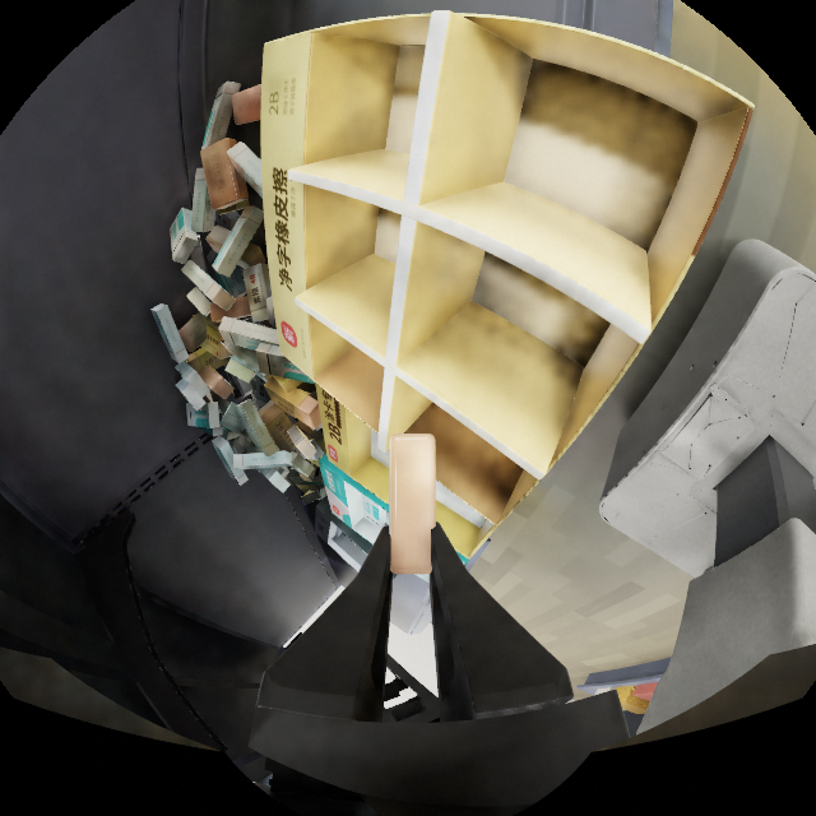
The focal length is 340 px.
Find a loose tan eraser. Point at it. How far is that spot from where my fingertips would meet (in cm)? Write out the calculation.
Where the fingertips would meet: pixel (410, 534), depth ~ 12.0 cm
Loose tan eraser: pixel (404, 533), depth ~ 10.9 cm
Ahead = object depth - fingertip depth = 10.9 - 12.0 = -1.1 cm
Right of the fingertips ~ -0.2 cm
Down from the fingertips ~ -0.5 cm
Straight-line distance = sqrt(ahead**2 + right**2 + down**2) = sqrt((-1.1)**2 + (-0.2)**2 + (-0.5)**2) = 1.2 cm
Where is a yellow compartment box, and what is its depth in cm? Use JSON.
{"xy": [449, 237], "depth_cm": 9.7}
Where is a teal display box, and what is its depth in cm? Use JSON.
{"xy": [347, 494], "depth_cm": 32.3}
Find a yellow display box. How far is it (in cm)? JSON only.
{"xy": [649, 156], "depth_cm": 6.7}
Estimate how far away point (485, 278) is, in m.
0.14
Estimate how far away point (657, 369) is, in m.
0.53
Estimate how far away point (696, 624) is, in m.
0.20
